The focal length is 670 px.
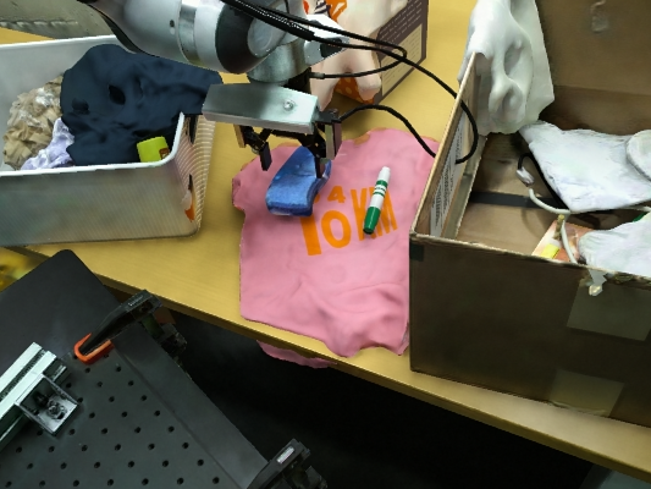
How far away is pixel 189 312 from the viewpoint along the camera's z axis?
921mm

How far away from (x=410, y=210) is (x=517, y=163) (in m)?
0.18

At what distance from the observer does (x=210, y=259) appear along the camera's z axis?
95.2cm

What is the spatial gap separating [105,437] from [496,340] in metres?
0.42

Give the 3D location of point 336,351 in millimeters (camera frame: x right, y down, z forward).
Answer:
(14, 133, 836)

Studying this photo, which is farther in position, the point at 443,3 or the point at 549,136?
the point at 443,3

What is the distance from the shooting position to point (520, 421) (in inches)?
30.01

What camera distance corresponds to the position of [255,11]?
24.78 inches

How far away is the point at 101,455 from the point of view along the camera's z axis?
27.00 inches

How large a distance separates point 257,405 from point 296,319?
821mm

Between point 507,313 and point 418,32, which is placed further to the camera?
point 418,32

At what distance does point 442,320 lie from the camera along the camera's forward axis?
700mm

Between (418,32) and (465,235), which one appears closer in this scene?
(465,235)

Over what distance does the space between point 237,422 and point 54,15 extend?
0.98m

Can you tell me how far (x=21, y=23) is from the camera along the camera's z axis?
1369mm

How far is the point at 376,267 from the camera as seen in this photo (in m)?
0.89

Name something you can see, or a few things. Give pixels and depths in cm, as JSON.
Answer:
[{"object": "green marker", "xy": [385, 179], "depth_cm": 97.5}, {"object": "white cloth", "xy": [508, 33], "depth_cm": 80.7}]

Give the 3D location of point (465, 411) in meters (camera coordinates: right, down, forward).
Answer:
(0.165, 0.196, 0.791)
